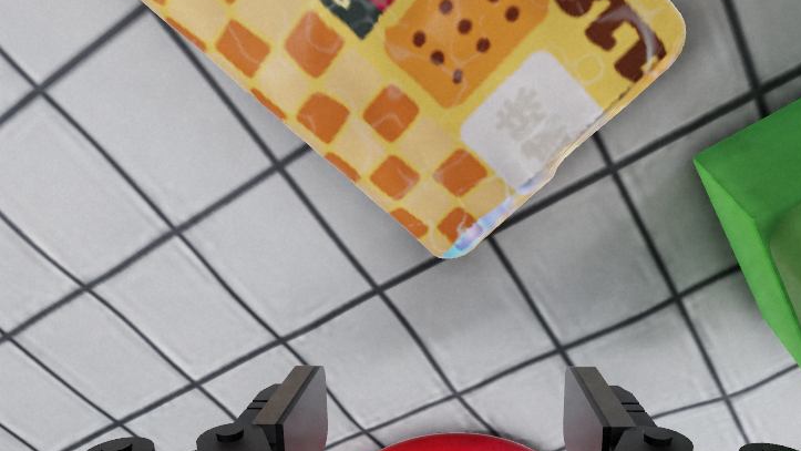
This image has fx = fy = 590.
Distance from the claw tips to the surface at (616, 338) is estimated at 2.6 inches.
